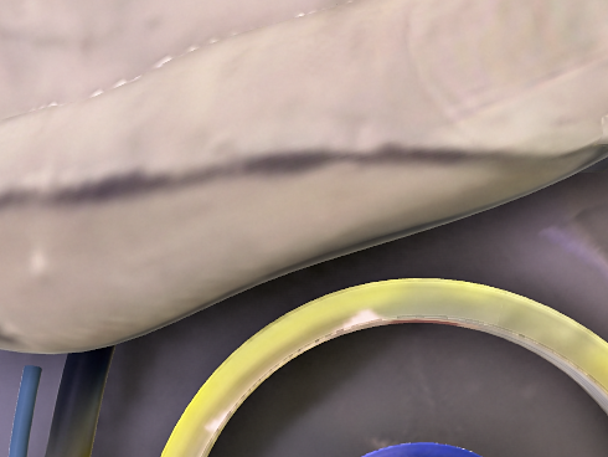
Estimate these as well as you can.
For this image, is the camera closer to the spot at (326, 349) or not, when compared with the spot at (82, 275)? no
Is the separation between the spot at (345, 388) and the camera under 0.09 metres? no
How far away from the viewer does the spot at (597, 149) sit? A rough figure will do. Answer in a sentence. The camera sees the spot at (597, 149) at a depth of 0.18 metres.
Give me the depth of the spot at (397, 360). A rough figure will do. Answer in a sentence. The distance from the camera to the spot at (397, 360) is 0.20 metres.
